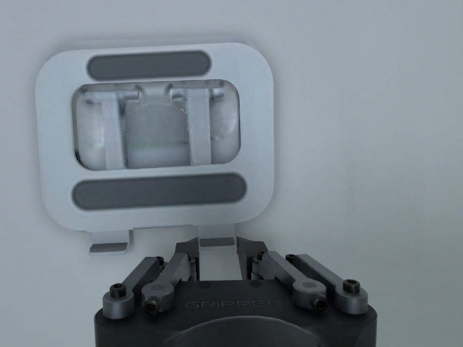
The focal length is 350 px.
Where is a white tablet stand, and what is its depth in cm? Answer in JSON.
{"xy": [171, 116], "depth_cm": 23.5}
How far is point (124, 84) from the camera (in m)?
0.234
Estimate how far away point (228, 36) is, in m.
0.233
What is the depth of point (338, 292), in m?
0.115
